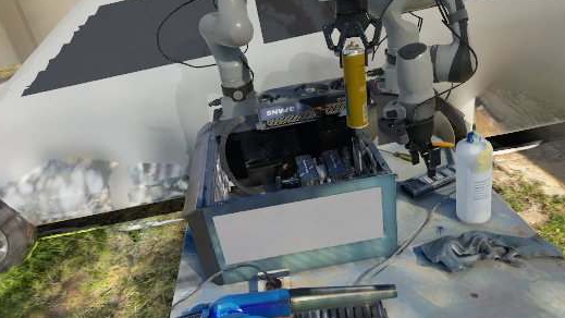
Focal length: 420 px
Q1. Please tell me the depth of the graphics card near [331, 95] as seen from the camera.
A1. Around 120 centimeters.

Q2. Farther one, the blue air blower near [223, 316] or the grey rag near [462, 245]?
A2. The grey rag.

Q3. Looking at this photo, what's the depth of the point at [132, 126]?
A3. Around 201 centimeters.

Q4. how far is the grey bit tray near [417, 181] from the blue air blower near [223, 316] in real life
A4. Around 72 centimeters.

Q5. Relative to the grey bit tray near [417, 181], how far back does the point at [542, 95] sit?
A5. Around 86 centimeters.

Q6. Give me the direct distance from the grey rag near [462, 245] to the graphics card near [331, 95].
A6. Around 51 centimeters.

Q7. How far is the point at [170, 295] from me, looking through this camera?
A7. Around 203 centimeters.

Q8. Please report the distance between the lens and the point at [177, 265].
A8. Around 221 centimeters.

